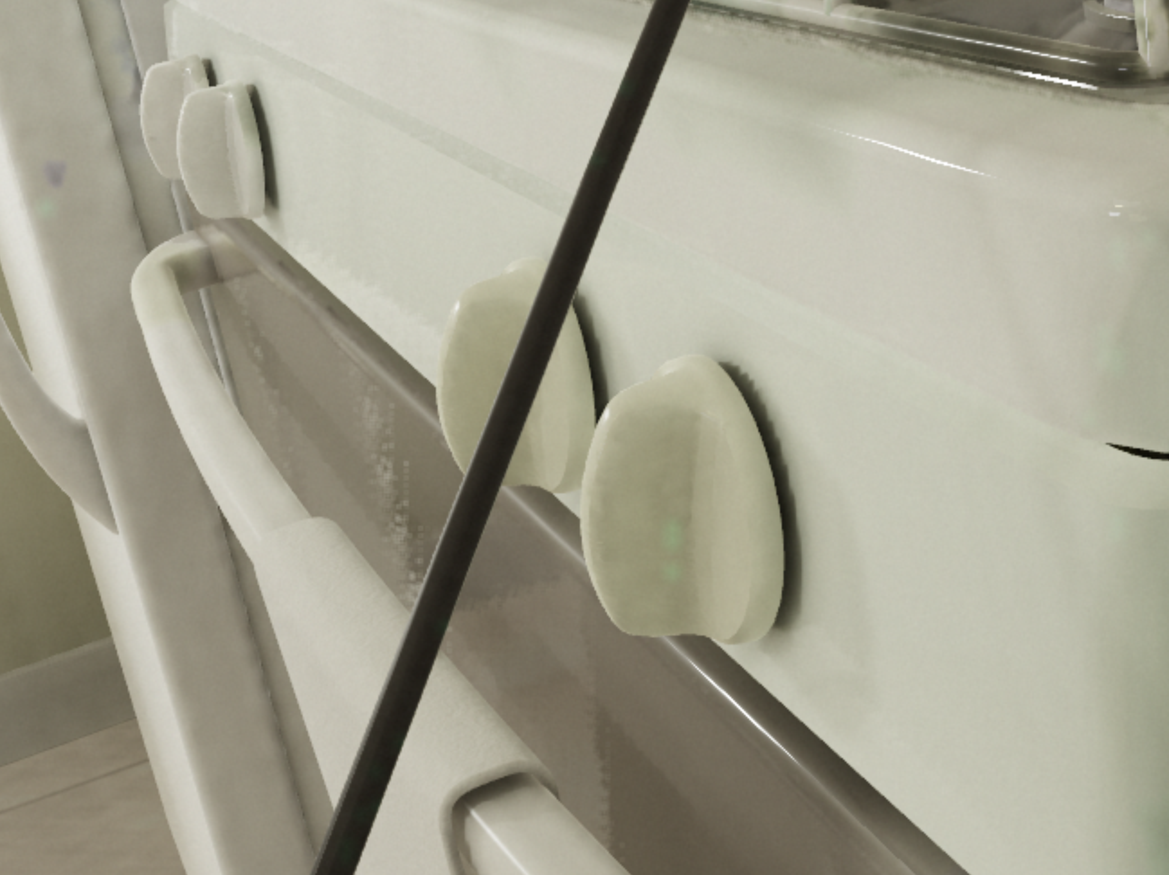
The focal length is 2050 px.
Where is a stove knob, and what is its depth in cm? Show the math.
Pixel: (705, 533)
Opposite edges: (681, 356), (681, 633)
Span in the image = 633 - 356 = 277 px
Real span ~ 5.1 cm
Depth = focal length * real span / span in the image = 2050 * 5.1 / 277 = 37.7 cm
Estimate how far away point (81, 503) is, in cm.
105.2
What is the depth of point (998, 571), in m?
0.285
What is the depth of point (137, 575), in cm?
104.4
